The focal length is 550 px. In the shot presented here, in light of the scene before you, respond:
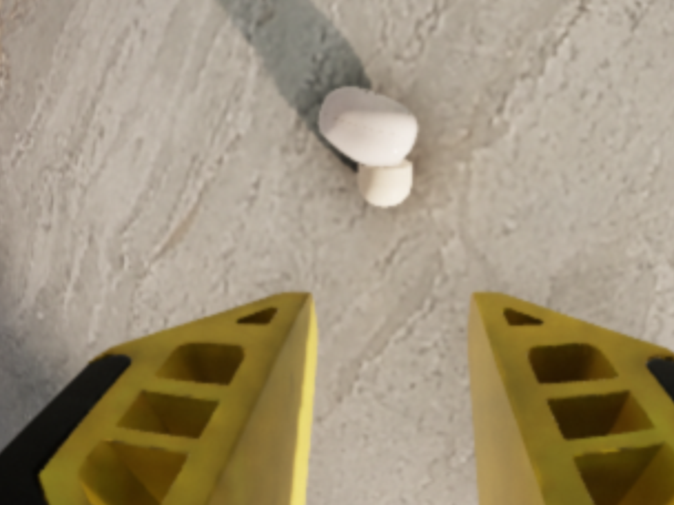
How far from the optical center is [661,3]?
105 mm

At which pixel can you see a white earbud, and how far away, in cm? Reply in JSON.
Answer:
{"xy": [391, 125], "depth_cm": 10.7}

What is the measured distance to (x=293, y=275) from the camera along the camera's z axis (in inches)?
5.29

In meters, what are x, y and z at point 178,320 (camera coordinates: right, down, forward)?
(-0.042, 0.019, 0.143)

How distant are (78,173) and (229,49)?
55 millimetres

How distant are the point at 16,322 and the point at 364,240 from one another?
0.377ft

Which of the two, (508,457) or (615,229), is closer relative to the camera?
(508,457)

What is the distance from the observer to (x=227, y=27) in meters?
0.124

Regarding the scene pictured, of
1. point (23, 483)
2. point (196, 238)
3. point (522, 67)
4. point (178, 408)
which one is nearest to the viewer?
point (23, 483)

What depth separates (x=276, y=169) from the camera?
129mm

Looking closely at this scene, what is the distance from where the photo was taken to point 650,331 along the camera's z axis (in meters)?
0.122

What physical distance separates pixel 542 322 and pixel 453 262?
49 mm

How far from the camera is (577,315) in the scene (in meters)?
0.124

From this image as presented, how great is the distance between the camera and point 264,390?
2.65 inches

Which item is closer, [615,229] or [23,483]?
[23,483]

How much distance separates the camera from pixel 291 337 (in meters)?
0.081

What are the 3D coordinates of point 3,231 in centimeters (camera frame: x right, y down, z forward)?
(-10.3, -0.3, 14.9)

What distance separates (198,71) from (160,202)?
3.4 centimetres
